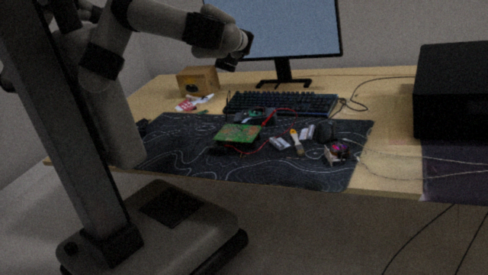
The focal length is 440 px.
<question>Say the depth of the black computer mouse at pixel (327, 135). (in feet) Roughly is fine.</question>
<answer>5 feet</answer>
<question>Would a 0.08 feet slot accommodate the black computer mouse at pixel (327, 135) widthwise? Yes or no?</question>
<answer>No</answer>
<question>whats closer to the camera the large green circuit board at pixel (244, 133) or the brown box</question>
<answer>The large green circuit board</answer>
